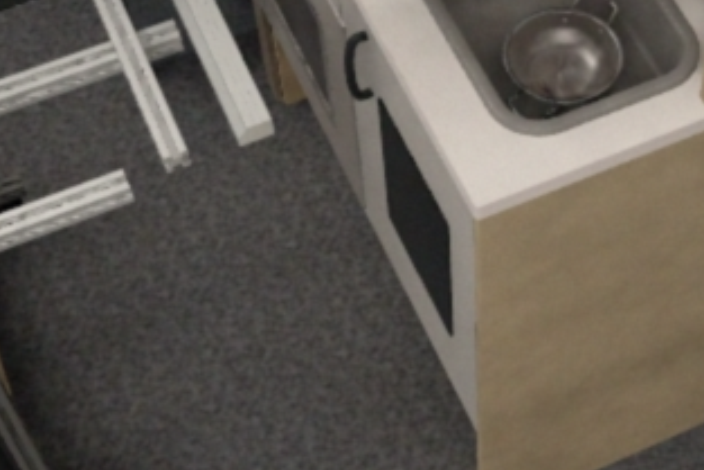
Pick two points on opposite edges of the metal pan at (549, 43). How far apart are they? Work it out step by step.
Actual size: about 9.9 cm
Edge pixels: (511, 78), (616, 31)
Size in pixels = sqrt((616 - 511)^2 + (78 - 31)^2) = 115 px
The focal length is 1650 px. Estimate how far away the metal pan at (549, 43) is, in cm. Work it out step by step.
Depth = focal length * actual size / size in pixels = 1650 * 9.9 / 115 = 142.0 cm
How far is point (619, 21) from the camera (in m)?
1.413
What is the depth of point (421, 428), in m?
1.828
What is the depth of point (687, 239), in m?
1.451
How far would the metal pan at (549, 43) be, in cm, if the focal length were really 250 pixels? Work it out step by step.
Depth = focal length * actual size / size in pixels = 250 * 9.9 / 115 = 21.5 cm
